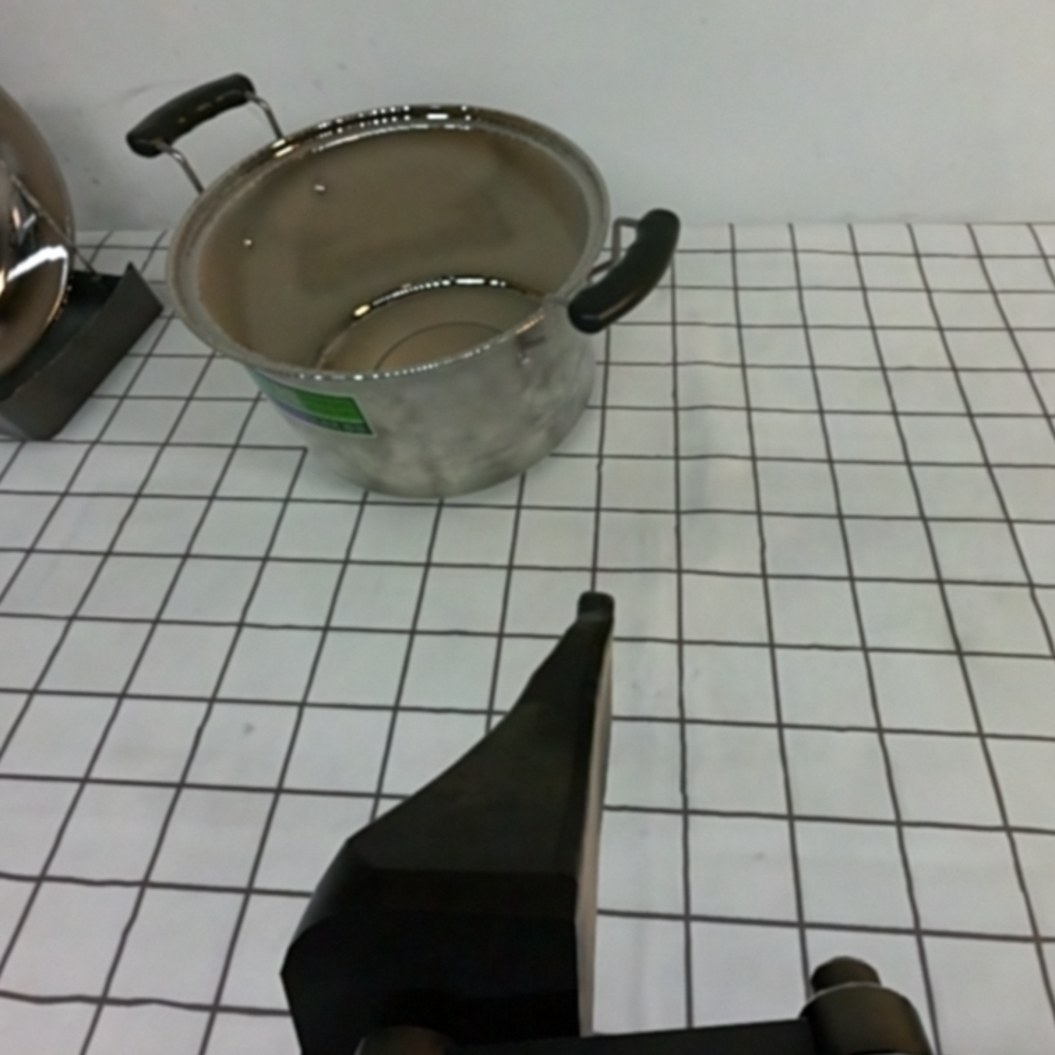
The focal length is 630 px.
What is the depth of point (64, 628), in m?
0.34
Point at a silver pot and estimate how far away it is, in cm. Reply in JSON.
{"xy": [306, 268], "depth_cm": 41.8}
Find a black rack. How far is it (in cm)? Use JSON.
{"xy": [83, 362], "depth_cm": 42.5}
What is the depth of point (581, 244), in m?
0.39
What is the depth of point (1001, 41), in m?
0.41
